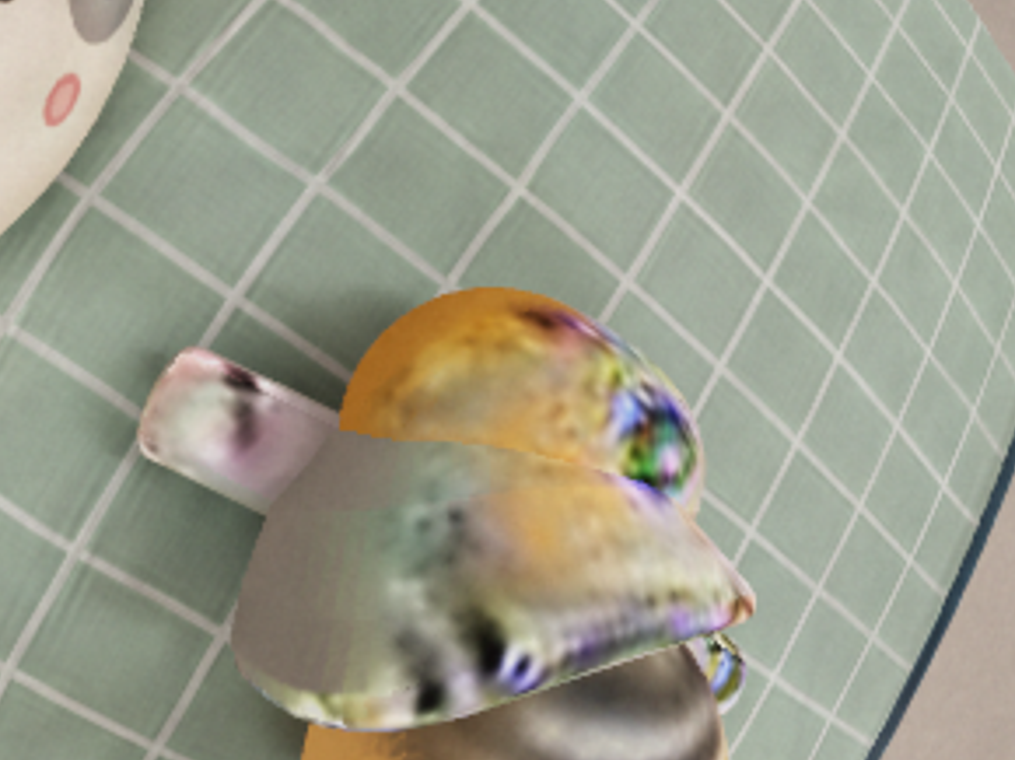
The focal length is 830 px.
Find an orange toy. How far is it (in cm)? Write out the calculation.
Position in the image: (467, 471)
Endpoints: (262, 695), (709, 542)
Size in pixels = √((709 − 262)² + (695 − 542)²) = 472 px
True size ≈ 9.4 cm
Depth = focal length × true size ÷ size in pixels = 830 × 9.4 ÷ 472 = 16.5 cm
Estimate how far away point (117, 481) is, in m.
0.202
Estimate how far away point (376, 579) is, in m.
0.143
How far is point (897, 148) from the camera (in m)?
0.310
